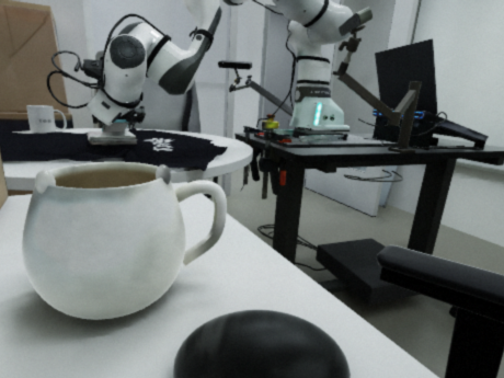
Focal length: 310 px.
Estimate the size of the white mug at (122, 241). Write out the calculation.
Actual size ≈ 14.4 cm
Edges: (21, 241), (218, 241)
Size in pixels = 218 - 21 = 197 px
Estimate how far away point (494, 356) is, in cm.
42.6
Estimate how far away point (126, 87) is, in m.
0.667
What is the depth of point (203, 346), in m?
0.168
